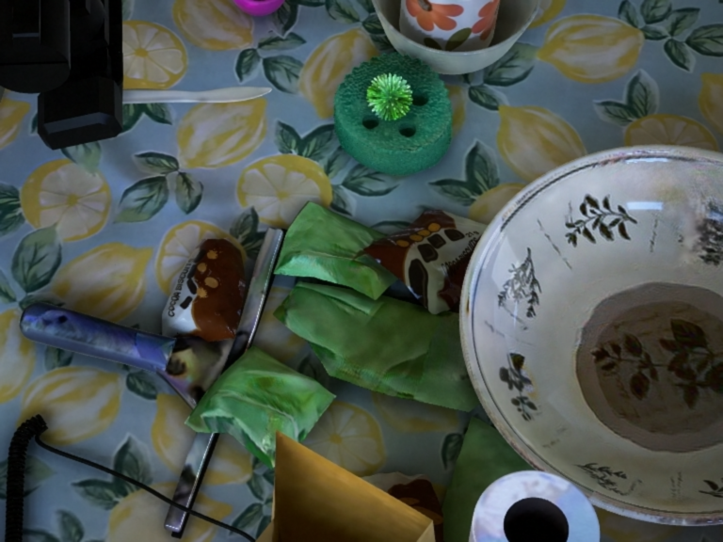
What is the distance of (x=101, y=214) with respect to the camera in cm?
201.3

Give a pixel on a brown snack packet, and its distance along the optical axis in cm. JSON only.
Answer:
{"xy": [206, 310], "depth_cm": 193.3}

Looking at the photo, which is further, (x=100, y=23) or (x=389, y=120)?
(x=389, y=120)

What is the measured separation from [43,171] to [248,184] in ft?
0.55

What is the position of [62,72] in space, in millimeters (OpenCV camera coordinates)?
(-214, -142, 1777)

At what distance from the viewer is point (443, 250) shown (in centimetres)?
198.1

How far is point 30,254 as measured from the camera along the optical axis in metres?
1.99

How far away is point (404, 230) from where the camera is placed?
199.4 centimetres

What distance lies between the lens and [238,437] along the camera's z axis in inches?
74.10

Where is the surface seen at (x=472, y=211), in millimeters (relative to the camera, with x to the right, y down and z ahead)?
(90, -49, 2027)

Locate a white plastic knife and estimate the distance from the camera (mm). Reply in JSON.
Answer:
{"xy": [165, 97], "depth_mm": 1983}

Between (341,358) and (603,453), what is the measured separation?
0.21m

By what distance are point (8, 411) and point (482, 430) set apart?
368mm

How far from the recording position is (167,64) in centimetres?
208.8

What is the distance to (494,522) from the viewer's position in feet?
5.20

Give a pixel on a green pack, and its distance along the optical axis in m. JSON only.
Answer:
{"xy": [265, 396], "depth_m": 1.896}

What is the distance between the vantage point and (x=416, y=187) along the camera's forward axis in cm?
203.6

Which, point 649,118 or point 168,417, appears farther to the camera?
point 649,118

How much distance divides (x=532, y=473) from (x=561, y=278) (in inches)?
15.89
